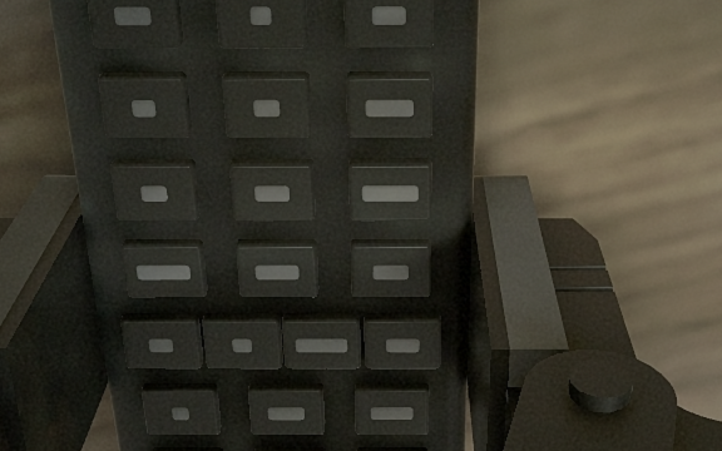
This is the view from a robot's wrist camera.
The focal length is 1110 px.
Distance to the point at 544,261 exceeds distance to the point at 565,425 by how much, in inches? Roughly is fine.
1
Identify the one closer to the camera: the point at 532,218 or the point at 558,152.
point at 532,218
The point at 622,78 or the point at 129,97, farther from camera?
point at 622,78
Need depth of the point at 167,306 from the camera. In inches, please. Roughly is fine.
5
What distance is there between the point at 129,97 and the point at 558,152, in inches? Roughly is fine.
2
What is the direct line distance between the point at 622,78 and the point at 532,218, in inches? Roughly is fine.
1
